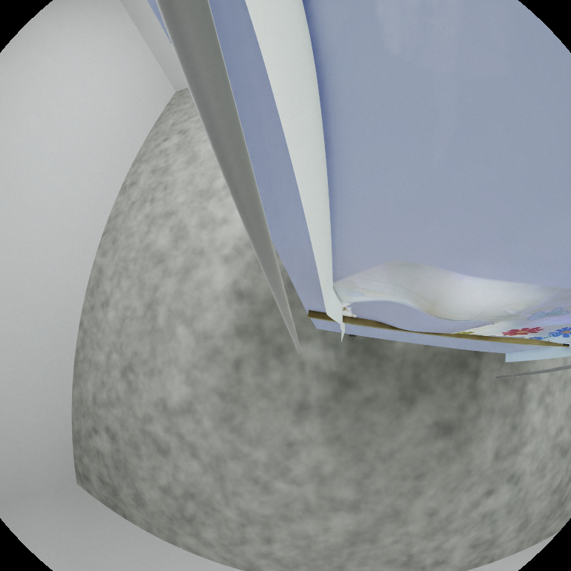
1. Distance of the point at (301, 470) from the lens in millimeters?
1263
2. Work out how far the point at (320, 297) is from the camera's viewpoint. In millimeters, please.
627
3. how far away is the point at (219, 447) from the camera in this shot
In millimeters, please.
1390
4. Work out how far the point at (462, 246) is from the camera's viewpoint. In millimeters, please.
265
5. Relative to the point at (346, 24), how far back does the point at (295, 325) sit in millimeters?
1456
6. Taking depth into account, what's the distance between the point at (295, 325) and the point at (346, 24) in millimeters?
1507
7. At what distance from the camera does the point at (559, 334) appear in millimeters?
480
